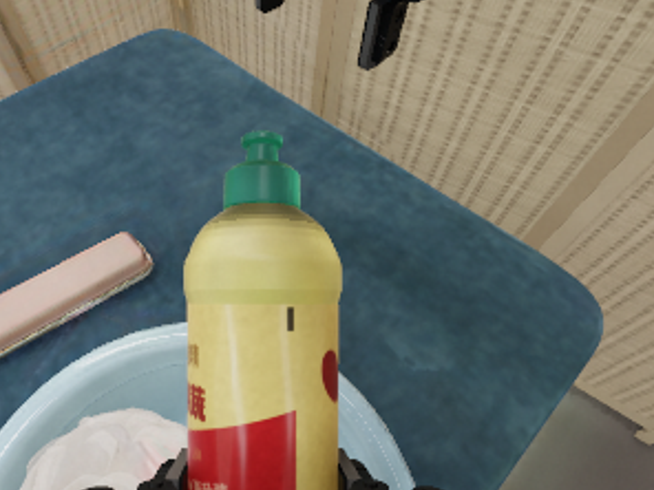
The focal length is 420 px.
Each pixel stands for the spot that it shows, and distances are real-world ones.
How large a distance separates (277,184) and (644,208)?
0.848 metres

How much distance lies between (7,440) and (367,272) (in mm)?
327

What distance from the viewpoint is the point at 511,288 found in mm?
446

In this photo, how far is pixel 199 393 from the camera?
5.56 inches

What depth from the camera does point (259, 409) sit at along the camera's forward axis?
0.134 metres

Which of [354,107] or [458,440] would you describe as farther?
[354,107]

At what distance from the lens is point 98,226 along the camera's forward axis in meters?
0.424

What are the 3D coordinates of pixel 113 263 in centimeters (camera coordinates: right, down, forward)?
(-20.2, 2.0, 36.9)

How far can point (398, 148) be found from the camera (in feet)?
3.244

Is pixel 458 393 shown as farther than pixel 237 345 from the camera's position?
Yes

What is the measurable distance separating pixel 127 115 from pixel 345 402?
471 mm

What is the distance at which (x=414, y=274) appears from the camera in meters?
0.440

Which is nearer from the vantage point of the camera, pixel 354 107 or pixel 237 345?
pixel 237 345

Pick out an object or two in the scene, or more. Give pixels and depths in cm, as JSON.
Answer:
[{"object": "pink case", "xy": [124, 257], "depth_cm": 37.5}]

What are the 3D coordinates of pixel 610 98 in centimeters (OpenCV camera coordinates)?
(40.7, -20.6, 74.8)

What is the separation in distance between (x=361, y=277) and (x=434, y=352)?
0.320 feet

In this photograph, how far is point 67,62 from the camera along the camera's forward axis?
0.889 m

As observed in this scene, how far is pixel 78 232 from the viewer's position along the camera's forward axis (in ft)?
1.363
